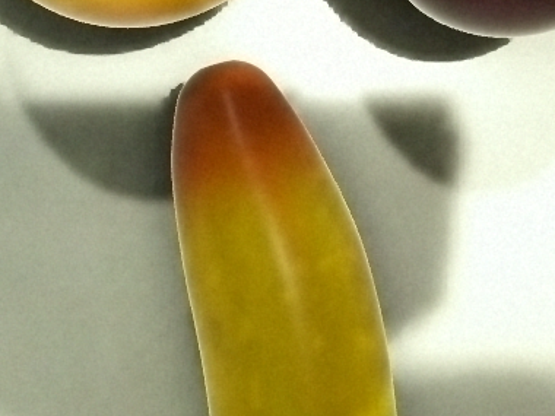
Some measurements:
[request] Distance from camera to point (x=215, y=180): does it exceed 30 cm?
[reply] no
